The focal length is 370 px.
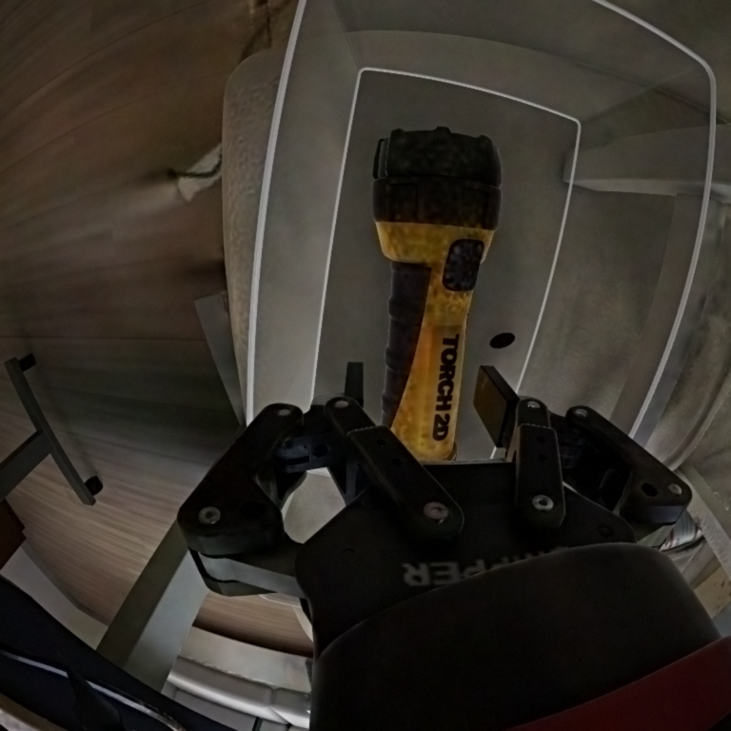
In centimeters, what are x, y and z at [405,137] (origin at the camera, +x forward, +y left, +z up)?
(13.9, -1.7, 10.0)

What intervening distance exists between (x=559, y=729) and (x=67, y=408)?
1.451m

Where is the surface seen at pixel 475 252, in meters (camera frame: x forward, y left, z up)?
(0.157, -0.050, 0.051)

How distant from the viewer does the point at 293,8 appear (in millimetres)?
439

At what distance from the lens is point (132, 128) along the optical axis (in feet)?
1.873

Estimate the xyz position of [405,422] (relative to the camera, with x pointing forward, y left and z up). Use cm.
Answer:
(19.5, -2.2, -3.0)

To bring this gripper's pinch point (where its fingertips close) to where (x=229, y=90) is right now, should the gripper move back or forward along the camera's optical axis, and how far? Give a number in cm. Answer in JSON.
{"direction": "forward", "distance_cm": 4.3}

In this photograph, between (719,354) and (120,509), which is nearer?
(719,354)

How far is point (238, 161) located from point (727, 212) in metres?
0.426

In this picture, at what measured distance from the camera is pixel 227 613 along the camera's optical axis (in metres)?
1.491

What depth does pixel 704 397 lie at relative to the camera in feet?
0.825

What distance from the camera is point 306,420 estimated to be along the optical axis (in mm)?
121

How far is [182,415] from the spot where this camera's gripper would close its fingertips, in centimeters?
89.2

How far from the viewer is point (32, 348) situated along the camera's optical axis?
904 mm

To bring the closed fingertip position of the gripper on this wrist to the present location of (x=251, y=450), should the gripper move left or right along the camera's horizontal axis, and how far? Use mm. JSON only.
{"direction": "left", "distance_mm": 56}

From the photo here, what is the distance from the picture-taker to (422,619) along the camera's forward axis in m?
0.037

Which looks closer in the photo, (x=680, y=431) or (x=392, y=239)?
(x=392, y=239)

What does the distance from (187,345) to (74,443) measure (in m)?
0.820

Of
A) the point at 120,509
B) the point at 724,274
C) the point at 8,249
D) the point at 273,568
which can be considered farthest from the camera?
the point at 120,509

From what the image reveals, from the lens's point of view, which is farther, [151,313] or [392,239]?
[151,313]

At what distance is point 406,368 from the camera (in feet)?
0.609

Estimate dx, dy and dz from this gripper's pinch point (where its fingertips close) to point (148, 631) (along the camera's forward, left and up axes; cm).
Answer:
(13.7, 28.7, -31.5)

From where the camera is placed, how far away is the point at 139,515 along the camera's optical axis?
3.903ft

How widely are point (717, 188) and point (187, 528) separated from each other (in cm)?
20.4

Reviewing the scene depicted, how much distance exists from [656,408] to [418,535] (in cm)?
14.6

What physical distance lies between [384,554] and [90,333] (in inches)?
42.79

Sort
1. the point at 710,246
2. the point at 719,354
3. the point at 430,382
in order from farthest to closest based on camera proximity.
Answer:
1. the point at 719,354
2. the point at 430,382
3. the point at 710,246
